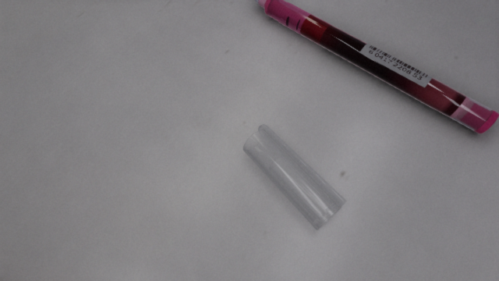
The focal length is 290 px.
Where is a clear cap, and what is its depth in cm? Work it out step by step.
Location: (272, 151)
Edges: (251, 135), (332, 216)
Span in pixels = sqrt((332 - 251)^2 + (216 - 135)^2) = 115 px
True span: about 3.9 cm
Distance = focal length * true span / span in pixels = 290 * 3.9 / 115 = 9.8 cm
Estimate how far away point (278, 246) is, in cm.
10.2
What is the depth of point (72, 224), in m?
0.109
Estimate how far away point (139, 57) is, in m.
0.145
